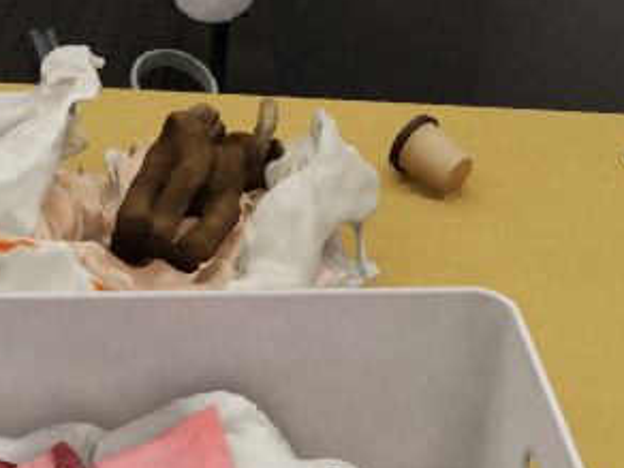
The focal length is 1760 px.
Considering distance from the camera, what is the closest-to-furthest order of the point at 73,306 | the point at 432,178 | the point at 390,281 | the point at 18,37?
the point at 73,306
the point at 390,281
the point at 432,178
the point at 18,37

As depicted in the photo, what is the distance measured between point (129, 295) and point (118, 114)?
1.779 ft

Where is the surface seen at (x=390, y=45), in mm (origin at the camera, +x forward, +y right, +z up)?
(2847, 126, 304)

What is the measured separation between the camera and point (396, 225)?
1.41 m

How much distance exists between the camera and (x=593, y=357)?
1277mm

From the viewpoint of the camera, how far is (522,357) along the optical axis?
1.00 m

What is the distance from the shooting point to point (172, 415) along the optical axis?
102.0cm

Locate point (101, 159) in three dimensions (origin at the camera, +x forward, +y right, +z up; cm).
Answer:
(145.9, -17.5, 6.2)

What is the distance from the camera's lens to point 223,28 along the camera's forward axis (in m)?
1.82

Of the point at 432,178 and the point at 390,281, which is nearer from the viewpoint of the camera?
the point at 390,281

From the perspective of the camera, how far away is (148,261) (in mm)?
1286

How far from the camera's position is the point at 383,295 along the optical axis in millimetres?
1030

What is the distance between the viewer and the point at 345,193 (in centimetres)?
124.0

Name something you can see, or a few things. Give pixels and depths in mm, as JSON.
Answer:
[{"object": "brown stuffed toy", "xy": [186, 186], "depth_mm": 1225}]

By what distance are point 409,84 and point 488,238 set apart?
1506 millimetres

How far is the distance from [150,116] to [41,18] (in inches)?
18.66

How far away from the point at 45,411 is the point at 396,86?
1907mm
